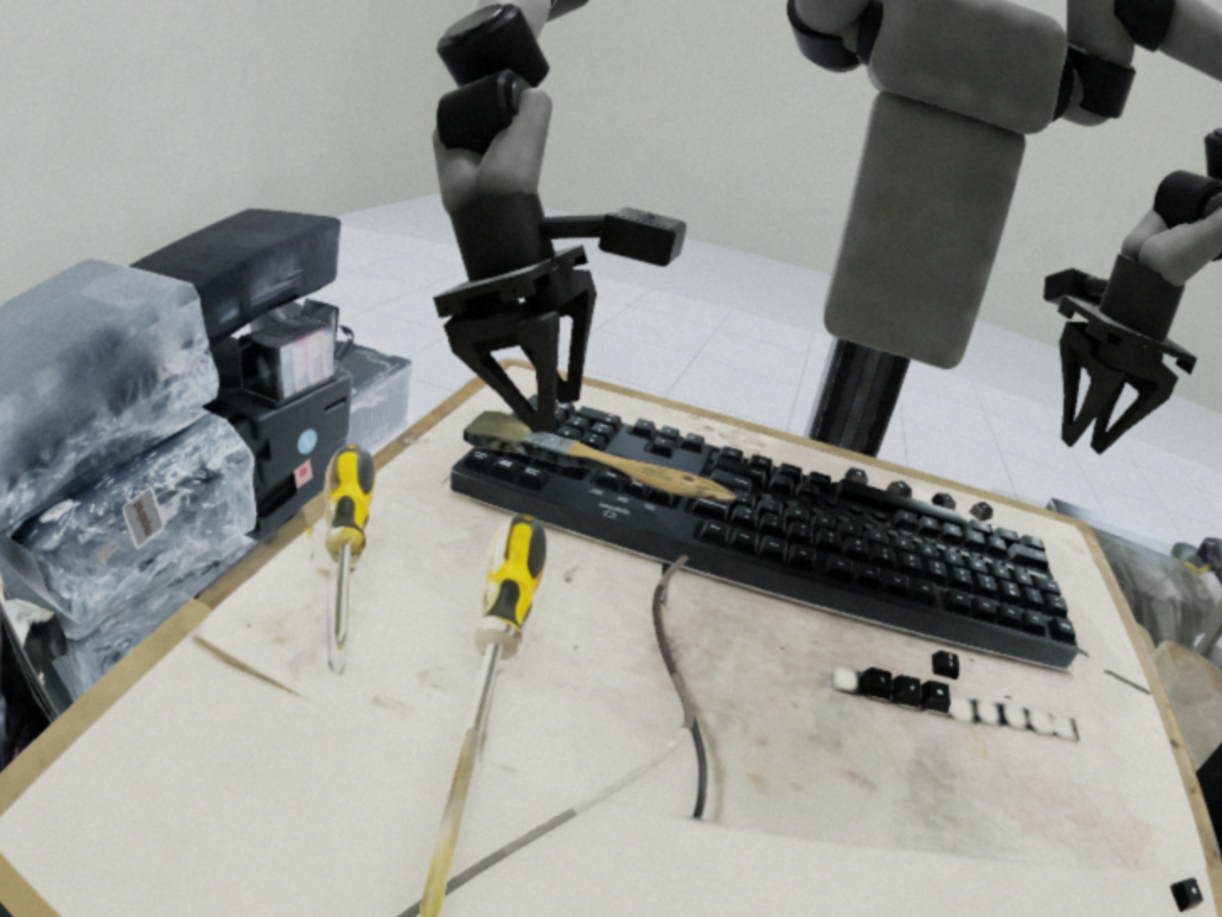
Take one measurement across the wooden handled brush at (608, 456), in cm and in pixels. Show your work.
Physical span ≈ 17.2 cm
Endpoints: (470, 424), (716, 482)
Span in the image = √((716 - 470)² + (482 - 424)²) = 253 px
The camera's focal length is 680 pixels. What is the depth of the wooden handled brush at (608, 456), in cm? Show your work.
Depth = focal length · physical span / span in the image = 680 · 17.2 / 253 = 46.2 cm
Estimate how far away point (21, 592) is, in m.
0.717
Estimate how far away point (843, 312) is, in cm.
70.0
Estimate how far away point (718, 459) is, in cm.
49.3
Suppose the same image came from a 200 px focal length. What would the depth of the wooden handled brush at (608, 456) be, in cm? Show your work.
Depth = focal length · physical span / span in the image = 200 · 17.2 / 253 = 13.6 cm
